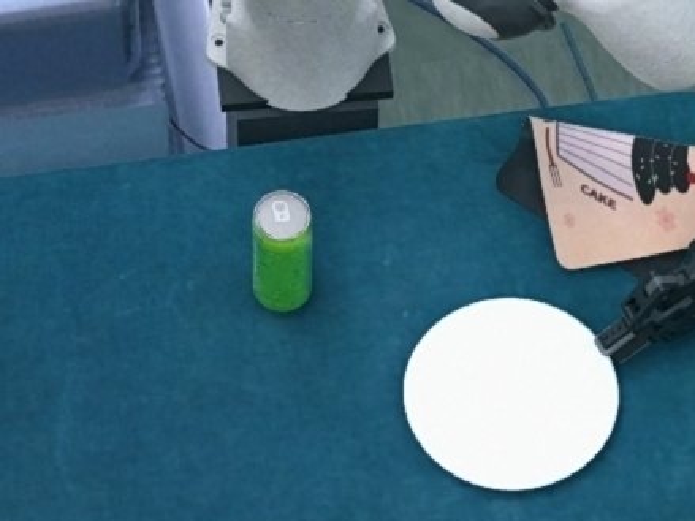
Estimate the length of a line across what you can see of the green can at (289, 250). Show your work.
Real size: about 5.5 cm
Opposite edges: (253, 250), (311, 250)
Size in the image = 311 - 253 = 58 px
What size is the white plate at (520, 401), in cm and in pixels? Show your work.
Real size: about 20.5 cm
Opposite edges: (404, 393), (619, 393)
Size in the image = 619 - 404 = 215 px
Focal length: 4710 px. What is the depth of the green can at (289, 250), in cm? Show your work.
Distance from the camera = focal length * real size / size in the image = 4710 * 5.5 / 58 = 446.6 cm
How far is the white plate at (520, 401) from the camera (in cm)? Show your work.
Distance from the camera = focal length * real size / size in the image = 4710 * 20.5 / 215 = 449.1 cm
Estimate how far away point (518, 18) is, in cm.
408.2
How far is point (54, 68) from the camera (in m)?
4.737
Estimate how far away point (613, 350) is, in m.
4.488
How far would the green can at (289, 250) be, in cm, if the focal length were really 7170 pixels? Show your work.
Distance from the camera = focal length * real size / size in the image = 7170 * 5.5 / 58 = 679.9 cm
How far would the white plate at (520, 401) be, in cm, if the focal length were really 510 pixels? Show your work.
Distance from the camera = focal length * real size / size in the image = 510 * 20.5 / 215 = 48.6 cm
